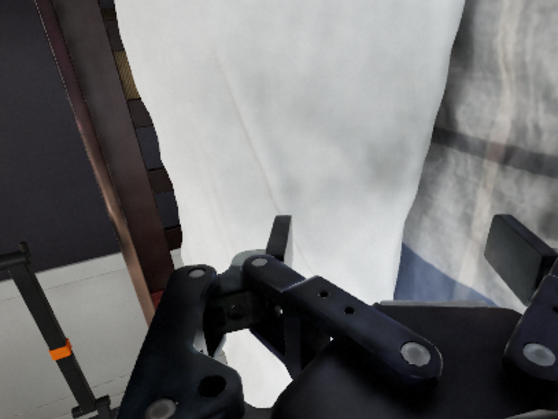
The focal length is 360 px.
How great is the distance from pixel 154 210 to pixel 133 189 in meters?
0.043

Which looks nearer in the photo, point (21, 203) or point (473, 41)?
point (473, 41)

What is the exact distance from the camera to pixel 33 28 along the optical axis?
1552 mm

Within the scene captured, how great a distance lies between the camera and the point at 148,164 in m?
1.867

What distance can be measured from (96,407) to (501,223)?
85.1 centimetres

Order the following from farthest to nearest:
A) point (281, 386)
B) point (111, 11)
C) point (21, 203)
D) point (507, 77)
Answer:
1. point (21, 203)
2. point (111, 11)
3. point (281, 386)
4. point (507, 77)

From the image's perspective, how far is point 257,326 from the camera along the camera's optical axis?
0.383ft

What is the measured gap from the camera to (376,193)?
20.3 cm

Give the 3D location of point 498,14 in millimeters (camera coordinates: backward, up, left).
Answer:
(-164, 88, -100)

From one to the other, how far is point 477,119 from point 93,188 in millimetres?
1887

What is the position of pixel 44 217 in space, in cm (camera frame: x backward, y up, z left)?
(-177.1, -4.5, 106.0)

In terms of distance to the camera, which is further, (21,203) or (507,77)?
(21,203)

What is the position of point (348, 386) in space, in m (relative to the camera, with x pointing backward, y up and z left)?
(-0.071, -0.037, -0.014)

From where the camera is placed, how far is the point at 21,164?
1676 millimetres

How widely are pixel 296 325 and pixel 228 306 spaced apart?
2.7 cm

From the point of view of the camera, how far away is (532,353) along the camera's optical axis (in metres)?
0.067

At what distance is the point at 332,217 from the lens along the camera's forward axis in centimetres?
21.5

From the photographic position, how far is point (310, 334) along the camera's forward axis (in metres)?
0.096

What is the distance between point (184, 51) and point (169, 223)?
6.105ft

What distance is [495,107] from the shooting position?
180mm

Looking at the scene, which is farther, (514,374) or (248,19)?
(248,19)

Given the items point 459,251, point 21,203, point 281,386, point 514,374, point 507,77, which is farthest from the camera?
point 21,203
